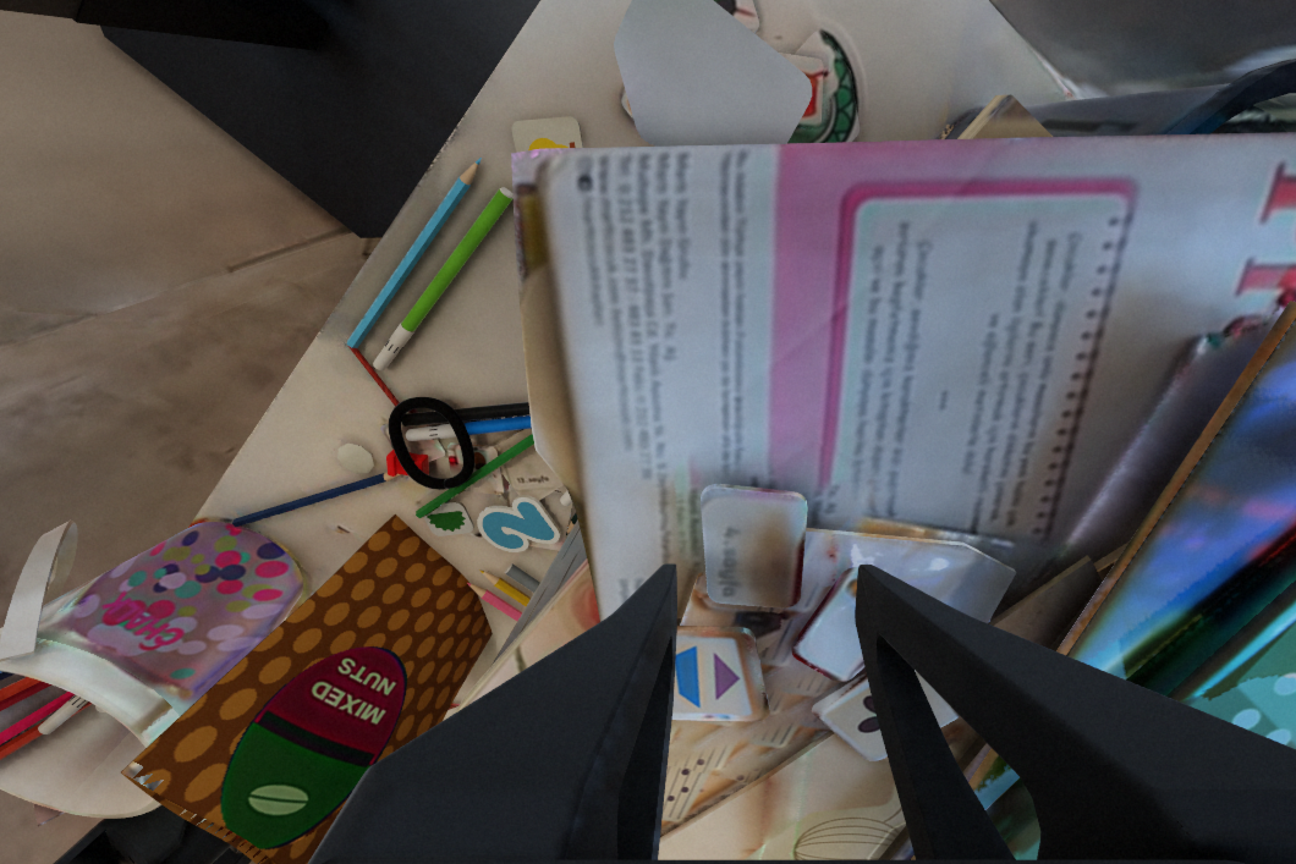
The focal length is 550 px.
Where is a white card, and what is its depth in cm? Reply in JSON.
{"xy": [774, 532], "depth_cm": 12.9}
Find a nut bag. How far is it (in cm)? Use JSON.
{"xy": [342, 682], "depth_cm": 36.0}
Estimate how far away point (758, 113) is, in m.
0.108
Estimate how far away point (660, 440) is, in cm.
13.0
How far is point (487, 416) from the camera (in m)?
0.373
